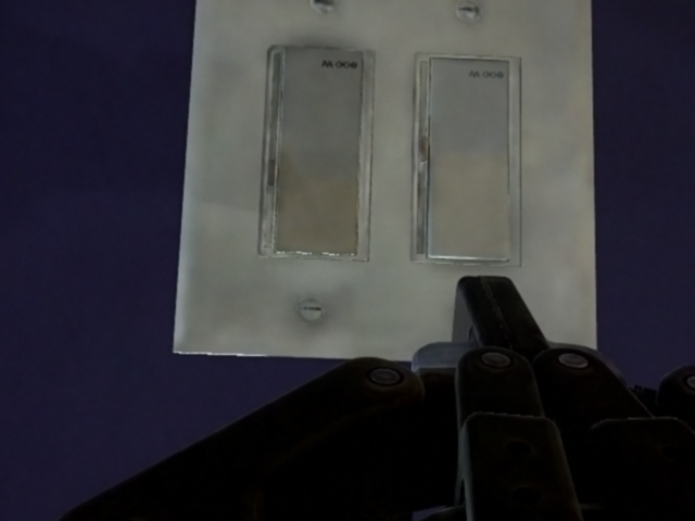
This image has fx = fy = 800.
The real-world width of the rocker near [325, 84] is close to 2.4cm.
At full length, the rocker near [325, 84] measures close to 6.3cm.
